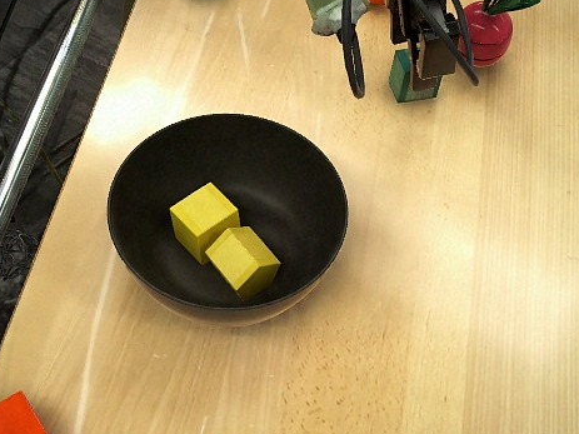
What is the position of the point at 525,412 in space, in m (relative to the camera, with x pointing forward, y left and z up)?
(0.668, -0.167, -0.138)

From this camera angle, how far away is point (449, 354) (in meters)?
0.689

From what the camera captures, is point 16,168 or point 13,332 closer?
point 13,332

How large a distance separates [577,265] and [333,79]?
264 millimetres

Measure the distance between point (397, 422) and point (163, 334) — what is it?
0.177 metres

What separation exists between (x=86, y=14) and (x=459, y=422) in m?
0.509

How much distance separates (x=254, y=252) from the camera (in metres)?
0.681

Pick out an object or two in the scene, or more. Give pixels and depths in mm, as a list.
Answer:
- red radish (487, 35): 813 mm
- yellow block (238, 250): 679 mm

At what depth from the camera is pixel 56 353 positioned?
26.27 inches

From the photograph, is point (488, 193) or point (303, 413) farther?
point (488, 193)

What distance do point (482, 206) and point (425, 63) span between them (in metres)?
0.133

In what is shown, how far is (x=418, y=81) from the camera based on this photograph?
2.551 feet

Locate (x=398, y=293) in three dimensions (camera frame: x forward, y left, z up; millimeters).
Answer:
(715, -82, -58)

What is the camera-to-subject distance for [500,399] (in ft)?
2.204

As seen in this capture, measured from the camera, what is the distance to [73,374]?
2.162 ft

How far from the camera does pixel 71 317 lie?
684 mm

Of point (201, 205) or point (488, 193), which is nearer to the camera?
point (201, 205)

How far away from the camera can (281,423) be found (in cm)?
65.0
